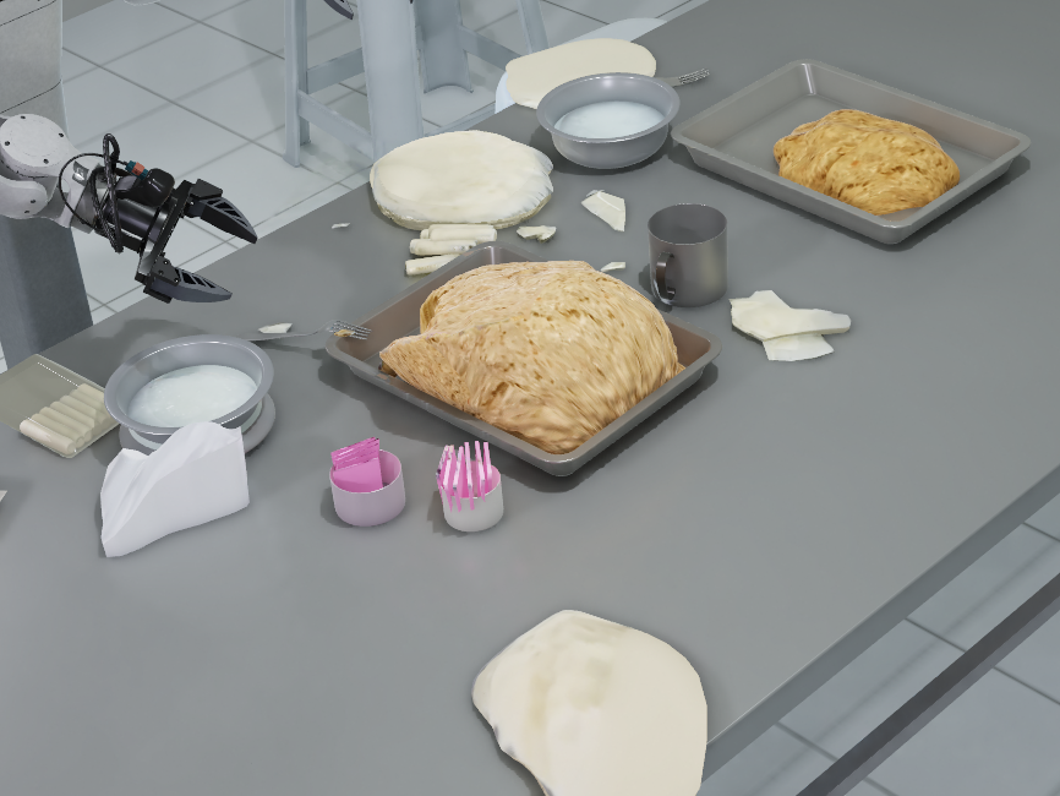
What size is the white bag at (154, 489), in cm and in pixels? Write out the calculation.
Real size ≈ 16.4 cm
Opposite edges: (101, 509), (244, 457)
Size in the image = √((244 − 101)² + (509 − 457)²) = 152 px
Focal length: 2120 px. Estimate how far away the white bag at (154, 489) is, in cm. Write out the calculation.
Depth = focal length × real size / size in the image = 2120 × 16.4 / 152 = 228.7 cm
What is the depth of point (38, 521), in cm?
224.9
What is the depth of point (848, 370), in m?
2.35
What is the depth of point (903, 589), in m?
2.04
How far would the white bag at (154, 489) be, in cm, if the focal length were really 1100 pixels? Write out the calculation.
Depth = focal length × real size / size in the image = 1100 × 16.4 / 152 = 118.7 cm
